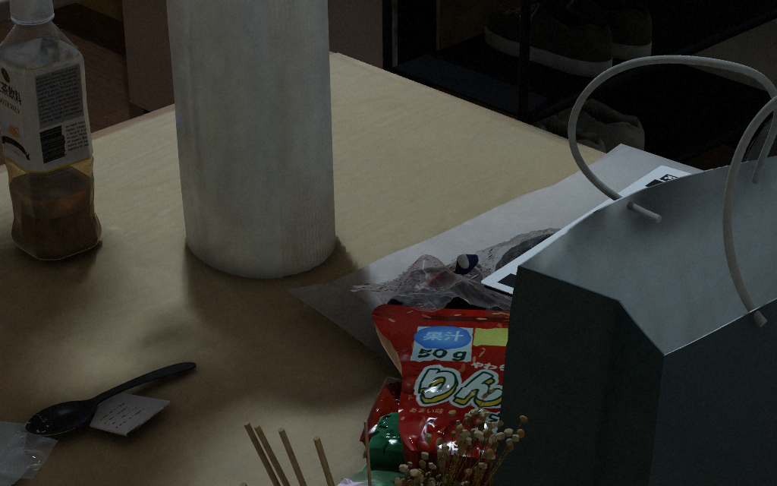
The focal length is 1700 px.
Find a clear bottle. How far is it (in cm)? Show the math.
Position in the image: (39, 184)
Edges: (34, 20), (59, 259)
Apparent size = √((59 − 34)² + (259 − 20)²) = 240 px
Physical size ≈ 19.0 cm
Distance = focal length × physical size / apparent size = 1700 × 19.0 / 240 = 134.6 cm
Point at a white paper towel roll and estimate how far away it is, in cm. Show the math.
Position in the image: (245, 102)
Edges: (177, 140), (332, 135)
Apparent size = √((332 − 177)² + (140 − 135)²) = 155 px
Physical size ≈ 12.0 cm
Distance = focal length × physical size / apparent size = 1700 × 12.0 / 155 = 131.6 cm
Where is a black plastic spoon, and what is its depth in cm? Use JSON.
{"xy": [73, 415], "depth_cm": 114.3}
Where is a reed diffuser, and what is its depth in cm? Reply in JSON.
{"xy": [479, 433], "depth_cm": 72.1}
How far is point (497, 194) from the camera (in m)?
1.442
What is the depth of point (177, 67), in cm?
128.5
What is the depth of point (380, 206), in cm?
142.4
